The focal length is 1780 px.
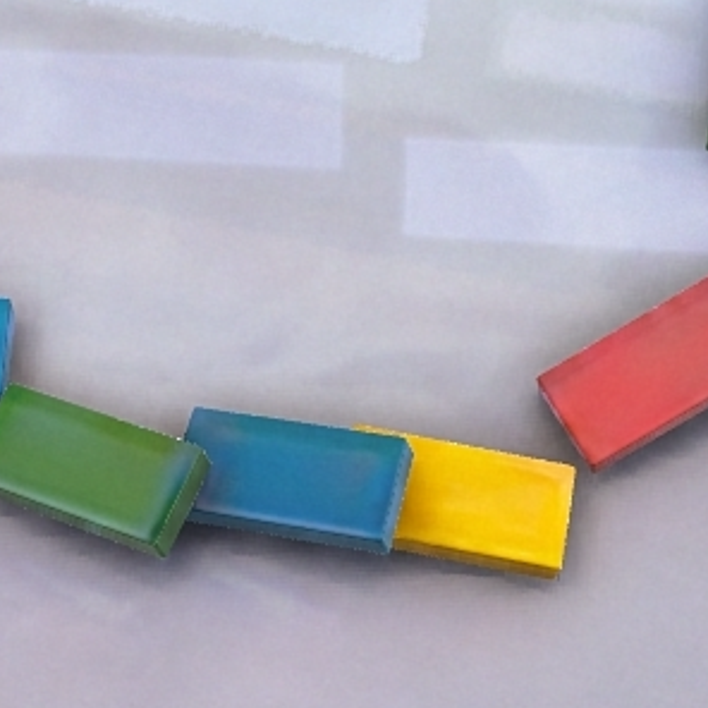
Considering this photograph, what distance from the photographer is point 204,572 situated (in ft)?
1.127

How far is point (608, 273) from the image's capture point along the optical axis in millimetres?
372

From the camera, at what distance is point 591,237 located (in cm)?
37.6

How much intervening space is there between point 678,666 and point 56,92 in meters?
0.177

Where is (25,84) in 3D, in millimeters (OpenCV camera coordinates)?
(-72, -59, 385)

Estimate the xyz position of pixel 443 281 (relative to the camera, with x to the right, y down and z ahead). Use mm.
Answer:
(18, -15, 370)

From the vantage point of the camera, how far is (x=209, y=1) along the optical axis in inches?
15.57

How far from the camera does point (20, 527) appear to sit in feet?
1.134

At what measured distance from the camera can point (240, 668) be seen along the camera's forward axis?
13.24 inches

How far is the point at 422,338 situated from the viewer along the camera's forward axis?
36.5cm

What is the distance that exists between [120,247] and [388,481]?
81 millimetres

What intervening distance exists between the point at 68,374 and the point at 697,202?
137 mm

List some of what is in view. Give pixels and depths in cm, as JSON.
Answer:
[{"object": "red block", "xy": [623, 381], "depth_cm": 35.1}, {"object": "green block", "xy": [56, 481], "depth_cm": 33.7}, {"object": "blue block", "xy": [283, 491], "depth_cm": 33.6}]

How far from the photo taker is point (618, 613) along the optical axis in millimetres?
344
